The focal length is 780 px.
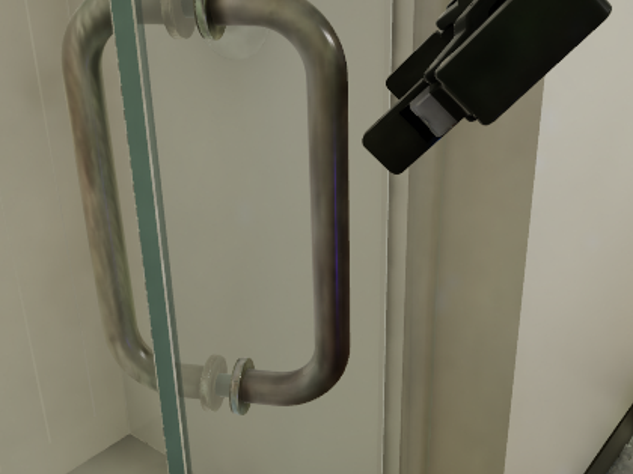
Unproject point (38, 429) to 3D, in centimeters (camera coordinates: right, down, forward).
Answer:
(-58.6, 40.7, 165.1)

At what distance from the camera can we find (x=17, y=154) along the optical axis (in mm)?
1455

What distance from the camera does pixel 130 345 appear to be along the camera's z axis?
1.388 feet

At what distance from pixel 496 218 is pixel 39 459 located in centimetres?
116.6

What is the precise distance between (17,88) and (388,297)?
0.781 m

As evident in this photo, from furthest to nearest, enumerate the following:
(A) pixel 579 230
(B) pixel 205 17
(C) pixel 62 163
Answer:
(C) pixel 62 163, (A) pixel 579 230, (B) pixel 205 17

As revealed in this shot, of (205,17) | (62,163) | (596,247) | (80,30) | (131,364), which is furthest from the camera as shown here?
(62,163)

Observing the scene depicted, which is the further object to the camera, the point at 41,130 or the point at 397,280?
the point at 41,130

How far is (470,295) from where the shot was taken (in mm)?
1091

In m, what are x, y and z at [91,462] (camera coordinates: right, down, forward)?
(-0.510, 0.512, 1.770)

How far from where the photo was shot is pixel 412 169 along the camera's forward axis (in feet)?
3.549

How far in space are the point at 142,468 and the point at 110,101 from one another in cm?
82.2

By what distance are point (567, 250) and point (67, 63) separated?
91.9cm

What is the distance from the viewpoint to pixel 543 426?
1.259 metres

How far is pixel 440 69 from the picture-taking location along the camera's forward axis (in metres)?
0.278

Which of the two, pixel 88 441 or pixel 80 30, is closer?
pixel 80 30

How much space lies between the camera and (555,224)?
106.9cm

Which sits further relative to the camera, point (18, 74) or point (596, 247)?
point (18, 74)

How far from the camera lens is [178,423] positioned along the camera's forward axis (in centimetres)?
34.9

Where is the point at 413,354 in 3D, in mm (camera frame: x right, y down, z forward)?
(149, 181, 1194)

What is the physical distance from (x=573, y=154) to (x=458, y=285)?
0.238 metres

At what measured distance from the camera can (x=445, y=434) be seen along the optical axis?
1211 mm

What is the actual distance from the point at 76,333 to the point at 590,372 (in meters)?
1.041
